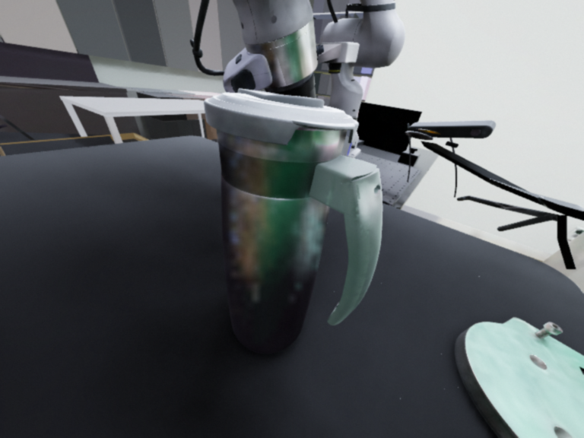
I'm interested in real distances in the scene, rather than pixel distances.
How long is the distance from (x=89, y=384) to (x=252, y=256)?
0.701 feet

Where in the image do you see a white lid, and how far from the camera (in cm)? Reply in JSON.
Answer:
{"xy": [243, 115], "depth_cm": 7.6}

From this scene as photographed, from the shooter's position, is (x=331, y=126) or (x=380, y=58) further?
(x=380, y=58)

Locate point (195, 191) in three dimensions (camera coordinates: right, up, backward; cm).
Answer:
(-25.0, 7.2, -47.9)

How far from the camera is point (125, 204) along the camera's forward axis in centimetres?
40.2

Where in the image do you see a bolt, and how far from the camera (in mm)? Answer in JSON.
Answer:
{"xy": [556, 331], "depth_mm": 221}

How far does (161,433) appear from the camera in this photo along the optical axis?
6.07 inches

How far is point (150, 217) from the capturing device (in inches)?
14.80

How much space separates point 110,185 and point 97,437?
0.493 m

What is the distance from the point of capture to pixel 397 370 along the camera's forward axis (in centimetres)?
20.8

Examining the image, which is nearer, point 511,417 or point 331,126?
point 331,126

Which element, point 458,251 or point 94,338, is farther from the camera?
point 458,251

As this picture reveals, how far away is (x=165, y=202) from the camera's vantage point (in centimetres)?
42.3

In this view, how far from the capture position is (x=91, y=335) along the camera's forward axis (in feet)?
0.667

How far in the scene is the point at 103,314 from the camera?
0.222 meters

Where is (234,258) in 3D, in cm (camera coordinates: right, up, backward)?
(-4.1, -2.8, -13.3)

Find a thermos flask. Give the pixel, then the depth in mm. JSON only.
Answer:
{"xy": [264, 202], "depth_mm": 102}

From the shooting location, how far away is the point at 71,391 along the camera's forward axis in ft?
0.551

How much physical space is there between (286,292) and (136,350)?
0.189m

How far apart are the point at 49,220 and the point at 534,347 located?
2.500 feet
